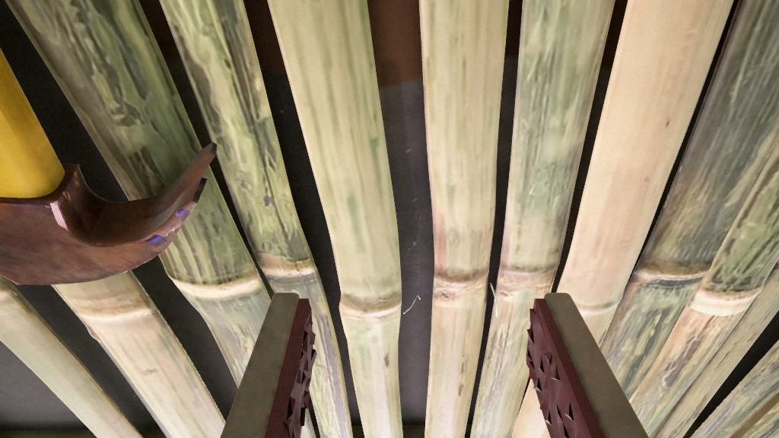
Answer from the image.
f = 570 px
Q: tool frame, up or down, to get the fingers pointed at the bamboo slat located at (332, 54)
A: up
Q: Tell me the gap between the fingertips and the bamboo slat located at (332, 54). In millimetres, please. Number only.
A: 88
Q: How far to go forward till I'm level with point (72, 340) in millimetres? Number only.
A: 166
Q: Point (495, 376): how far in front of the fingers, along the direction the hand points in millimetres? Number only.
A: 152
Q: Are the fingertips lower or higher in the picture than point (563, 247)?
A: lower
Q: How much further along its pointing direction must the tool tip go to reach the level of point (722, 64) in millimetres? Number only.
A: 83
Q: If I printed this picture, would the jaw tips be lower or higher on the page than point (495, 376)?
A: higher
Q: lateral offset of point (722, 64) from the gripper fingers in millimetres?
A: 98 to the right
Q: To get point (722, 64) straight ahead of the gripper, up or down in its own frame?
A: up
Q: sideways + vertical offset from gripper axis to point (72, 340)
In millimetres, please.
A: 192 to the left; 136 down
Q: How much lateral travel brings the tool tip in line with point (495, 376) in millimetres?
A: 54 to the right
